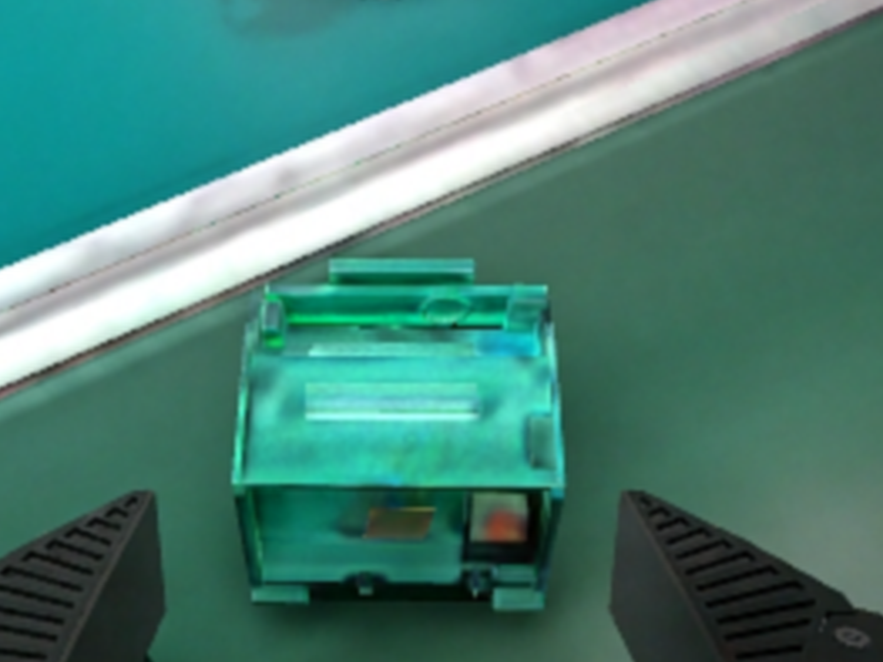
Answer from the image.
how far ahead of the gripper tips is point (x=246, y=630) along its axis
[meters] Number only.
0.021
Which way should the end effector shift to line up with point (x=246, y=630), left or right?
left
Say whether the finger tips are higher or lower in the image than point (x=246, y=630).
higher
